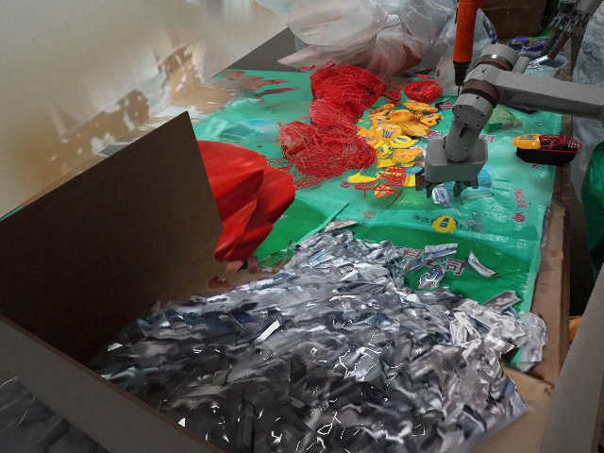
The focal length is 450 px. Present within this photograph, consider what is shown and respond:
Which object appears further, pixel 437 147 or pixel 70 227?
pixel 437 147

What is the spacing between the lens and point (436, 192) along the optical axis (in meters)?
0.890

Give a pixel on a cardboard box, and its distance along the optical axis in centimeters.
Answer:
(51, 274), 49.6 centimeters

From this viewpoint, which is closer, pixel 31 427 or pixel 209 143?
pixel 31 427

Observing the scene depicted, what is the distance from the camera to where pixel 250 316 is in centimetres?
60.5

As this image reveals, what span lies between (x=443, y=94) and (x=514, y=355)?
83.2cm

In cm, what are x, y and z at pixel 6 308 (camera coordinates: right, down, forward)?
(-30.6, 8.4, 46.4)

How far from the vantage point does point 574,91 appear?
0.492m

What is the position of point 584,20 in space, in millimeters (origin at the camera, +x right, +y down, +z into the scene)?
(722, -526, 1146)

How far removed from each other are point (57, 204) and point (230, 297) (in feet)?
0.918

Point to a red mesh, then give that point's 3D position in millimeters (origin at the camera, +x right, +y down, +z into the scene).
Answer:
[335,150], at (73, -166, 981)

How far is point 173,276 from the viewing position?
65.6 centimetres

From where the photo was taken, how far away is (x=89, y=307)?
0.549 m

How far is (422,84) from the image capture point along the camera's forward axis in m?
1.233

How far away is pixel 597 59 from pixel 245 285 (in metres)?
1.543

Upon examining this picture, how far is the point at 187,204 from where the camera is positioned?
0.643 metres

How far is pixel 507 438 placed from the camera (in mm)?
510

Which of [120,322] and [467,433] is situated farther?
[120,322]

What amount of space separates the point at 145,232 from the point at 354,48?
0.826m
